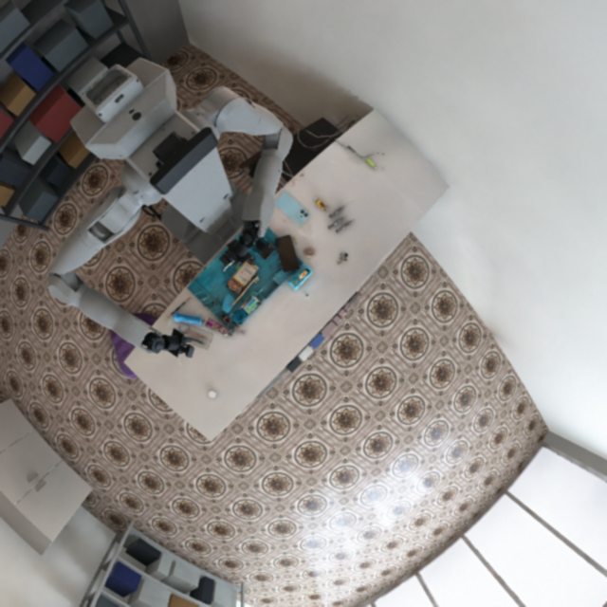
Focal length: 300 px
Prompt: Compute the depth of the teal repair mat at pixel (203, 282) in camera coordinates.
Response: 4.3 ft

Prompt: Determine whether the point at (292, 453) or the light blue phone back cover at pixel (291, 210) is closer to the camera.
Response: the light blue phone back cover at pixel (291, 210)

Prompt: In this photo, does the point at (349, 354) lie less than 3.4 ft from the point the shot was taken from?
Response: no

Prompt: Let me know the depth of the black phone at pixel (285, 253).
Response: 4.3 ft

Prompt: 2 ft: is the clear phone case at pixel (204, 334) farther than that from the camera?
Response: yes

Prompt: In three-dimensional space, how far apart are the teal repair mat at pixel (203, 282) and the point at (356, 334)?
Response: 4.2 ft

Prompt: How distant is the light blue phone back cover at pixel (291, 210) from the point at (292, 453)?
Response: 6.1 ft

Prompt: When you look at this photo, can you tell me which of the two, the point at (252, 63) or the point at (494, 165), is positioned farther away from the camera that took it?
Response: the point at (252, 63)

